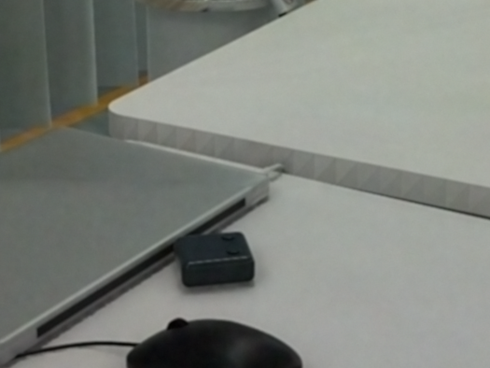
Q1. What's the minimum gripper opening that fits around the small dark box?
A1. Approx. 5.6 cm

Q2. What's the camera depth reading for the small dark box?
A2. Approx. 107.2 cm

